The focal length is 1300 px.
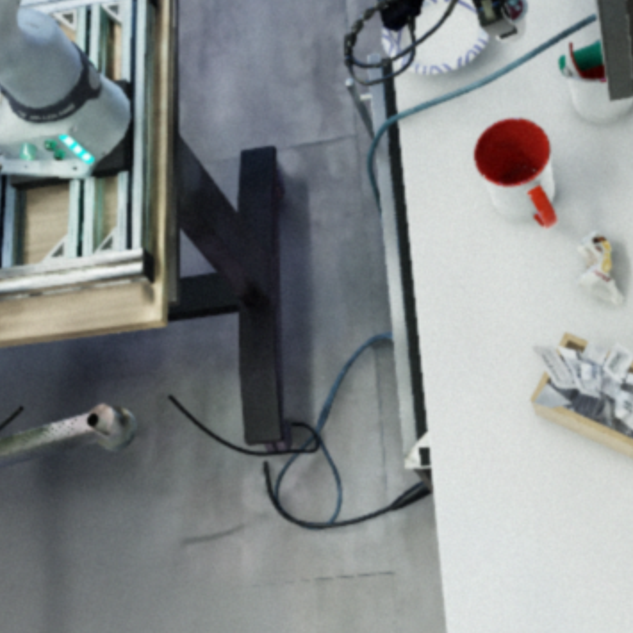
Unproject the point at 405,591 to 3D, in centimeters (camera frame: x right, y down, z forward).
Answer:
(16.3, 50.0, 236.1)

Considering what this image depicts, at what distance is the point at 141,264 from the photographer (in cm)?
183.9

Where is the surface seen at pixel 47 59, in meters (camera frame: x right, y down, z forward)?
(-0.353, -0.336, 1.716)

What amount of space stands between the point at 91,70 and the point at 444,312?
0.618 m

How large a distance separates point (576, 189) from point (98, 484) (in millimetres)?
1342

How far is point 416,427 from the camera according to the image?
63.73 inches

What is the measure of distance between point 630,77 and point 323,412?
163.2 cm

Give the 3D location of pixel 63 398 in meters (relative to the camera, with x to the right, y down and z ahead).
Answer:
(-0.523, 0.170, 2.694)

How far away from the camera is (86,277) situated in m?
1.856

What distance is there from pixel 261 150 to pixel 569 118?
1079 mm

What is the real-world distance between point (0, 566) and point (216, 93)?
1.102 metres

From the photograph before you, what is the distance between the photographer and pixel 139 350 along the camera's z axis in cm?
268.6

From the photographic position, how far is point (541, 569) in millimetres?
1455

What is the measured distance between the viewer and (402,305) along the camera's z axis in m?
1.673

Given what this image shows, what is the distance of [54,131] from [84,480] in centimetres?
98.2

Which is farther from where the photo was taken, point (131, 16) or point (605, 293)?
point (131, 16)

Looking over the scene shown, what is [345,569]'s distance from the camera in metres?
2.405

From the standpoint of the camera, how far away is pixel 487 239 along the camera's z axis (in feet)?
5.304

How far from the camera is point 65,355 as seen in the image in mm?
2729
